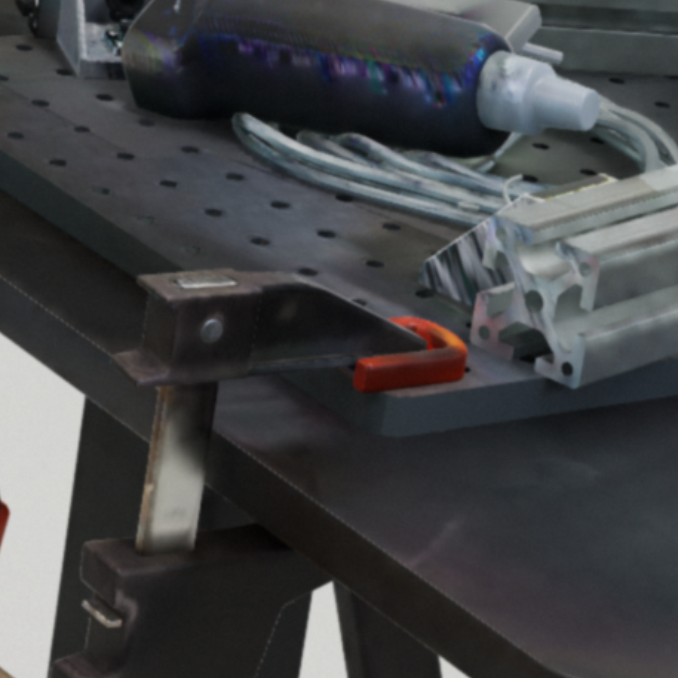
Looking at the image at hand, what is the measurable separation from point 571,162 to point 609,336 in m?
0.195

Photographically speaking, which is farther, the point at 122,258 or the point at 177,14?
the point at 177,14

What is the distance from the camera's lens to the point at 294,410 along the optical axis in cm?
114.0

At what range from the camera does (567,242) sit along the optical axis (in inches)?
45.09

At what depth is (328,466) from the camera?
3.630 feet

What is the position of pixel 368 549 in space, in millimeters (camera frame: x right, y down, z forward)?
(8, 55, 1066)

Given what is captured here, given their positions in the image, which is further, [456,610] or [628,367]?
[628,367]

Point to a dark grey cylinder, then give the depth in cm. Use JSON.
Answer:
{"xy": [341, 36], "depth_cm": 128.2}

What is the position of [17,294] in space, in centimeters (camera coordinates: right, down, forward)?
(-9.5, -1.3, 119.6)

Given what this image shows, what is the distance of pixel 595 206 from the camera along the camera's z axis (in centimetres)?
117.7

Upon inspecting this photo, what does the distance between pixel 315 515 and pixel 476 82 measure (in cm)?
22.6

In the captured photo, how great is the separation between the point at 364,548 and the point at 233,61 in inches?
10.95

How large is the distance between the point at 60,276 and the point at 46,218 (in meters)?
0.048

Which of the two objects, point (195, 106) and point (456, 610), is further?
point (195, 106)

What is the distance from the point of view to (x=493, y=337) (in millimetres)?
1167

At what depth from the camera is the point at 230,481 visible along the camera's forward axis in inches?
43.89

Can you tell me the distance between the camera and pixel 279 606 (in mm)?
1142

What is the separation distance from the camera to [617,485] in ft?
3.686
